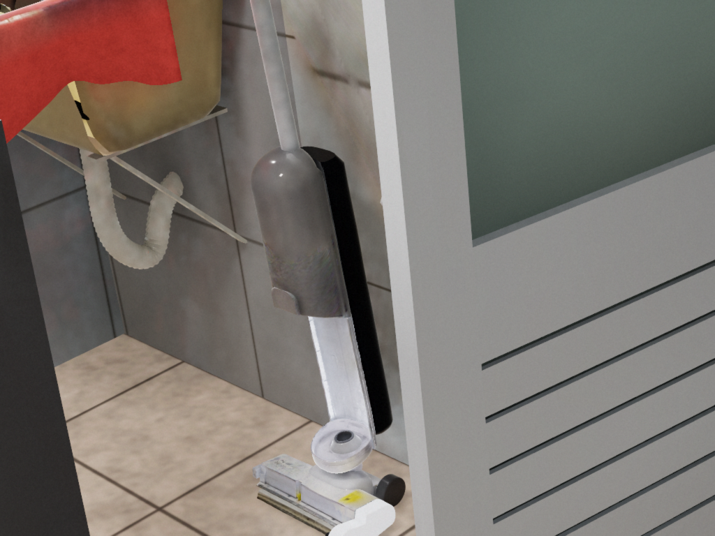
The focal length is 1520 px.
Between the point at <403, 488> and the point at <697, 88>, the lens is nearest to the point at <697, 88>.
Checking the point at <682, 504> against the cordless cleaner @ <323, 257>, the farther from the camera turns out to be the cordless cleaner @ <323, 257>.
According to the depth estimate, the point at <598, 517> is 1.4 m from the camera.
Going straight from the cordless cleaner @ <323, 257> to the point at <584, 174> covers 1.1 m.
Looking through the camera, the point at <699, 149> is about 1.3 m away.
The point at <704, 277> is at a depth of 1.3 m.
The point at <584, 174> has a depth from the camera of 1.2 m.
